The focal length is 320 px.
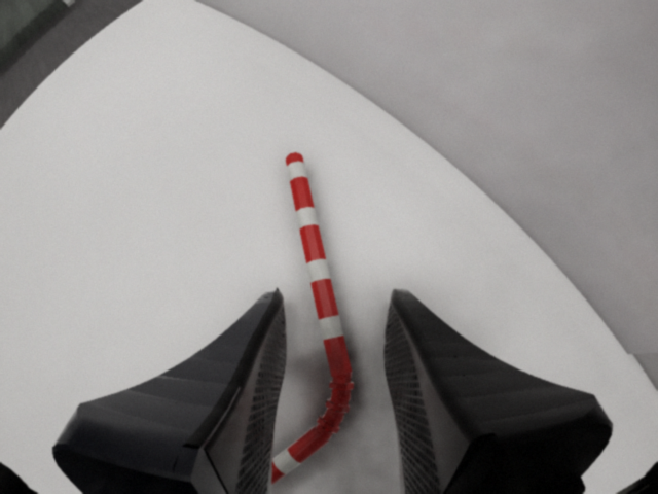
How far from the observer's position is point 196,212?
12.5cm

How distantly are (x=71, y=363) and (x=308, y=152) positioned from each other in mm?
143

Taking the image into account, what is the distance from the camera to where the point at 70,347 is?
0.11 metres

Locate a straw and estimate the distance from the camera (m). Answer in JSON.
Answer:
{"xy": [326, 316], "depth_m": 0.106}

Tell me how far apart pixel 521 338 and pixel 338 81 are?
0.462 feet

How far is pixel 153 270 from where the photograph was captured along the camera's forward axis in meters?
0.12

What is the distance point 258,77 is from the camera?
0.14 m

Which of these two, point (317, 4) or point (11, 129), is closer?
point (317, 4)

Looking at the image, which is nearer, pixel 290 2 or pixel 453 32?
pixel 453 32

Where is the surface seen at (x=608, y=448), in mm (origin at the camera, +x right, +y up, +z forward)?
(134, -96, 92)

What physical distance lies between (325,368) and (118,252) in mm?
99

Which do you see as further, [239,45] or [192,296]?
[239,45]

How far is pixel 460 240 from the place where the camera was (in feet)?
0.40

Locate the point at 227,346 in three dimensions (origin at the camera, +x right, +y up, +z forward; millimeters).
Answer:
(-20, -20, 61)

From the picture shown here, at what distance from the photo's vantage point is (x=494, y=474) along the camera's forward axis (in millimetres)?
29

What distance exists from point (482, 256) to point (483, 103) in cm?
5.9

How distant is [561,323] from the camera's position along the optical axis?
0.364 feet

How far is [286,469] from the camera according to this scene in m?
0.09
